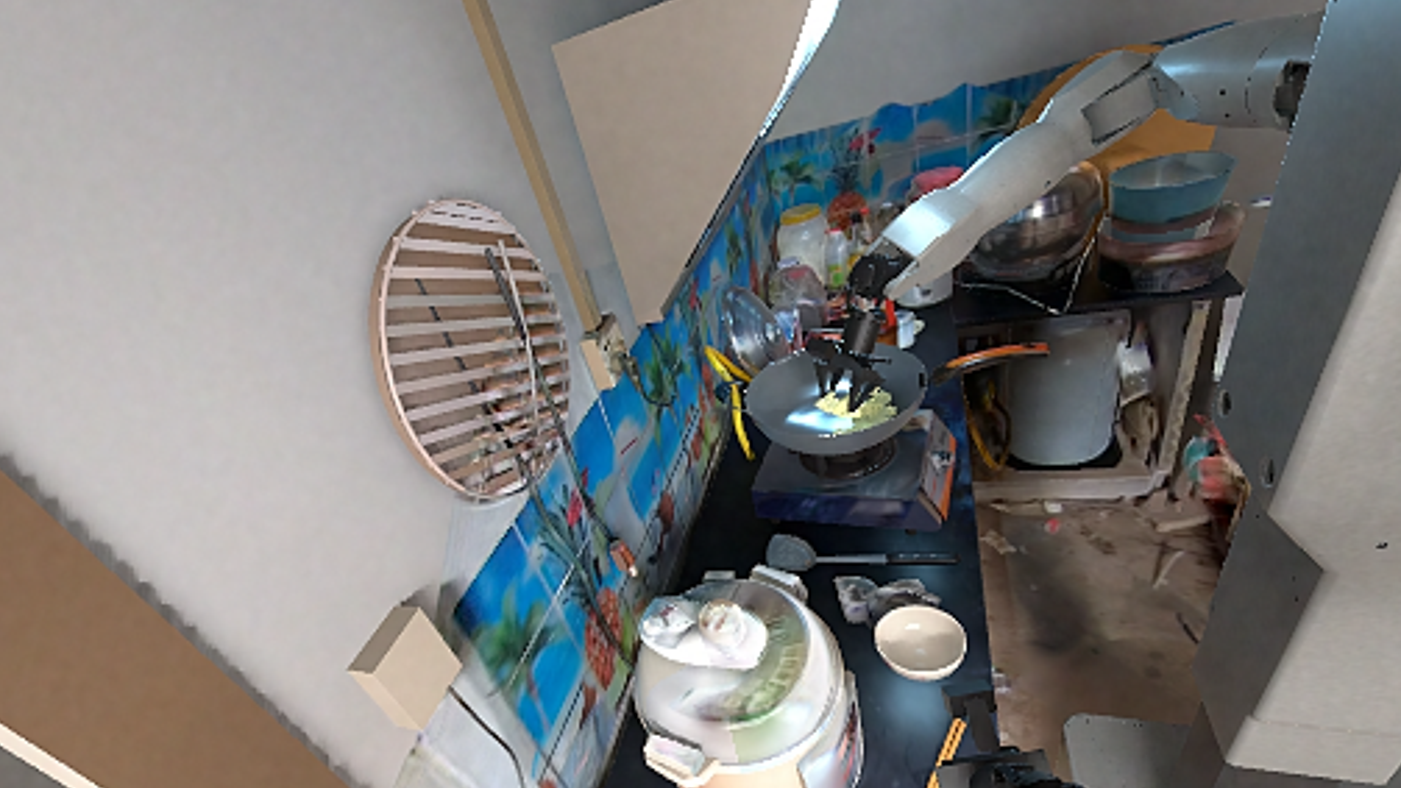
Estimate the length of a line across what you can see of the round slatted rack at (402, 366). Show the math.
Real size ≈ 32.6 cm
Edges: (439, 200), (498, 497)
Size in pixels = √((498 - 439)² + (497 - 200)²) = 303 px
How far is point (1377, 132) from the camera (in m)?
0.451
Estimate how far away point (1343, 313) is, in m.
0.491
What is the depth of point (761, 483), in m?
1.302
